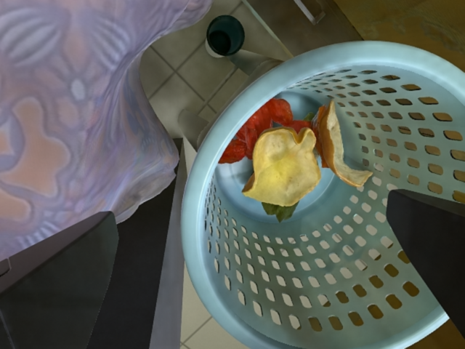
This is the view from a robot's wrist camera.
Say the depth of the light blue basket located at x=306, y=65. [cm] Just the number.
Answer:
24.7
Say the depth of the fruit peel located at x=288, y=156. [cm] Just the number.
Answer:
46.0
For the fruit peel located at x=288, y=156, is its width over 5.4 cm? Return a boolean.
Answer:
True
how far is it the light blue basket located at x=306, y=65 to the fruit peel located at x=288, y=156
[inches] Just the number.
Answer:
8.7
